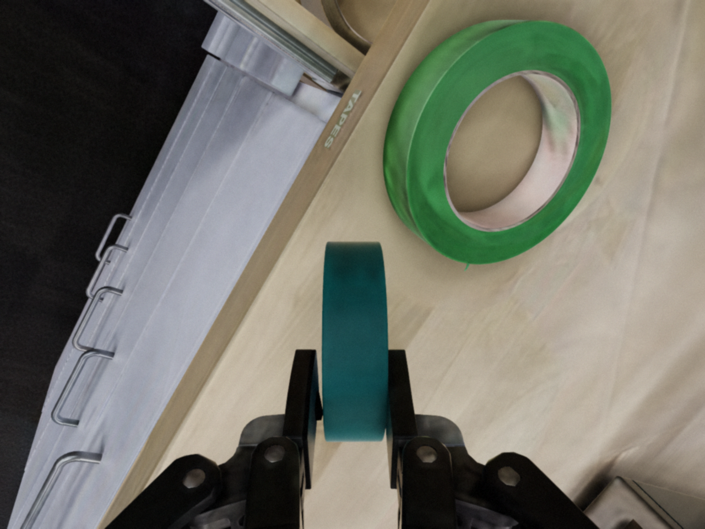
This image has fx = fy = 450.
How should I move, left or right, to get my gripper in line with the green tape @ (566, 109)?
I'd say right.
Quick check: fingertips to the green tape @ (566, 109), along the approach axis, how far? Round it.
Something like 5 in.
